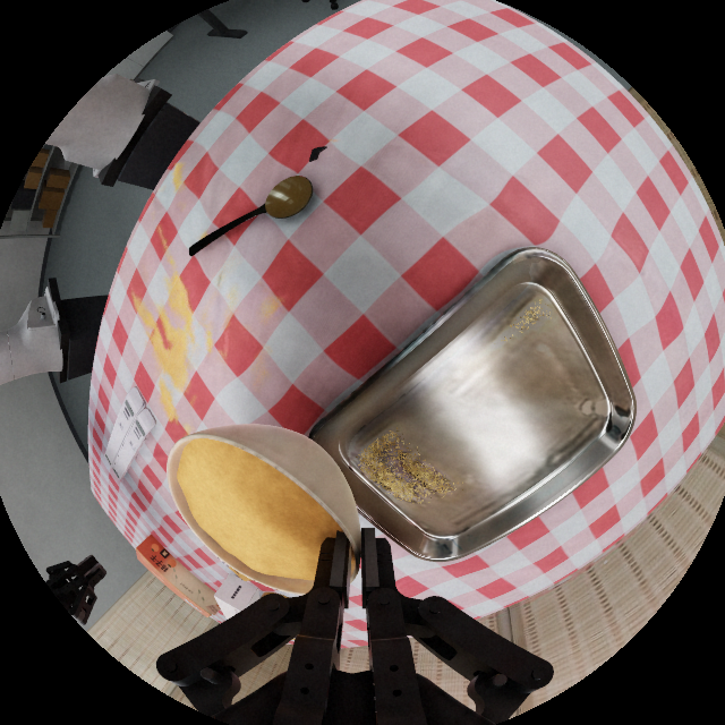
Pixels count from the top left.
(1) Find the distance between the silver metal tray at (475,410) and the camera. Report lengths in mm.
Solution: 185 millimetres.
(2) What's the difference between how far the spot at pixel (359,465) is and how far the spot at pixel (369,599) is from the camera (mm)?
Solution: 145 millimetres.
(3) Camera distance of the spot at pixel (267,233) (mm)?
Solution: 188 millimetres.
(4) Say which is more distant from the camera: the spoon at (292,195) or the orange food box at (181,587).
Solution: The orange food box.
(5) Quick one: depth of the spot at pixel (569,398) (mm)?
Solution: 166 millimetres.
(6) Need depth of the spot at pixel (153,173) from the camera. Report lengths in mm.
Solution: 262 millimetres.
